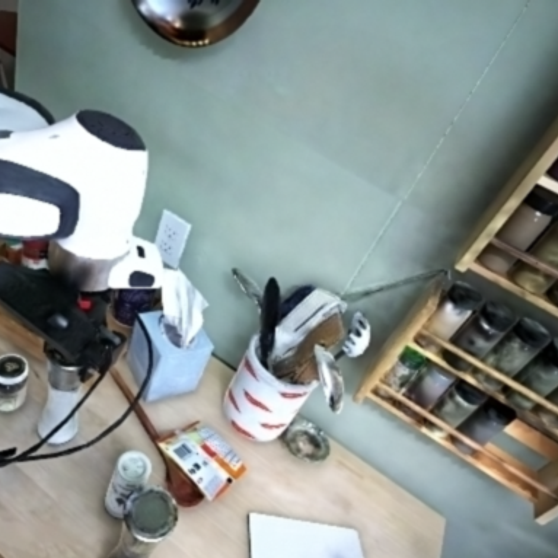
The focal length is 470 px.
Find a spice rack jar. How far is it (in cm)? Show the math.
Pixel: (491, 316)
Edges: (464, 351), (505, 307)
Span in pixels = √((505 − 464)² + (351 − 307)²) = 60 px
Real span ≈ 8.2 cm
Depth = focal length × real span / span in pixels = 470 × 8.2 / 60 = 64.2 cm
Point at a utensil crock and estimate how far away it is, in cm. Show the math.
Pixel: (251, 392)
Edges: (236, 372), (294, 415)
Span in pixels = √((294 − 236)² + (415 − 372)²) = 72 px
Real span ≈ 12.9 cm
Depth = focal length × real span / span in pixels = 470 × 12.9 / 72 = 84.2 cm
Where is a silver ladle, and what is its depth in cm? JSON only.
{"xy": [331, 372], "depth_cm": 66.8}
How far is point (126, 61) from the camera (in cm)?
84.9
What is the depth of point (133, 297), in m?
0.955
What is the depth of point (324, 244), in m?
0.800
